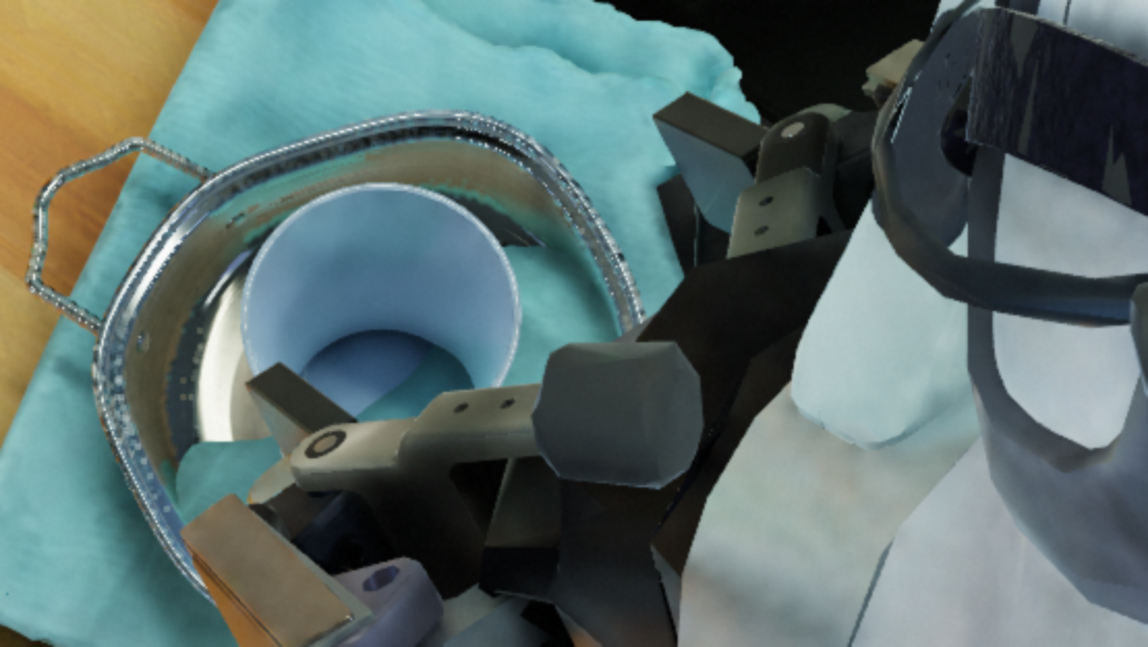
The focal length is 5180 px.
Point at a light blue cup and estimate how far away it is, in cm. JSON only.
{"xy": [413, 285], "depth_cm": 94.2}
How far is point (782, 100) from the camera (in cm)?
156.9
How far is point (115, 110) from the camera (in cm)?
98.9
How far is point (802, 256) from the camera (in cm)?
69.7
